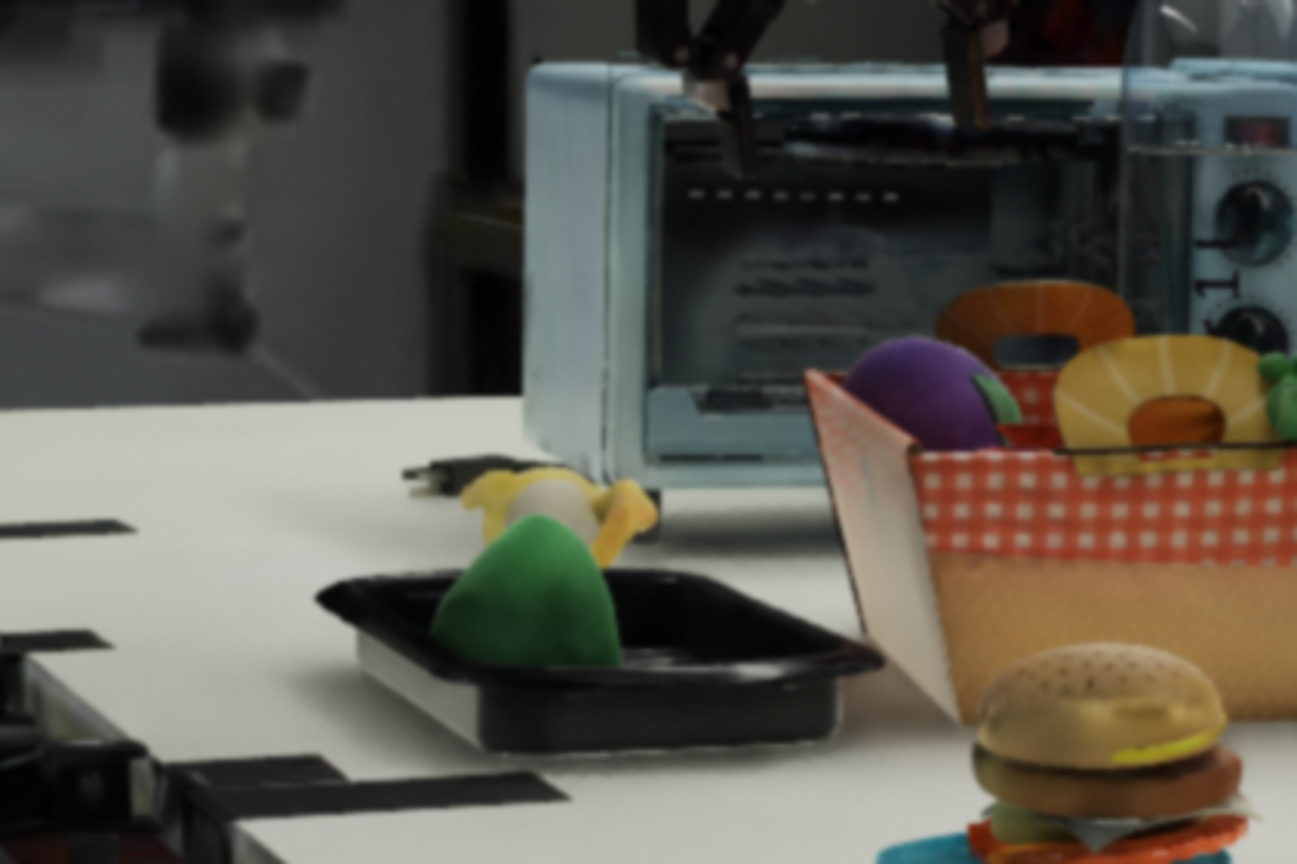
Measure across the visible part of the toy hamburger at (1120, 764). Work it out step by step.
Real span ≈ 7.4 cm
Edge pixels: (971, 764), (1241, 764)
Apparent span = 1241 - 971 = 270 px
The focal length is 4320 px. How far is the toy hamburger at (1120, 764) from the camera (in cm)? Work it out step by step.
Distance = focal length · real span / apparent span = 4320 · 7.4 / 270 = 118.4 cm
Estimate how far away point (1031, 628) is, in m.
1.456
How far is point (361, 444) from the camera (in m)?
2.322
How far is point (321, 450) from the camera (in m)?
2.291
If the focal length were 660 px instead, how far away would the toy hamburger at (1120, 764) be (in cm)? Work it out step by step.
Distance = focal length · real span / apparent span = 660 · 7.4 / 270 = 18.1 cm
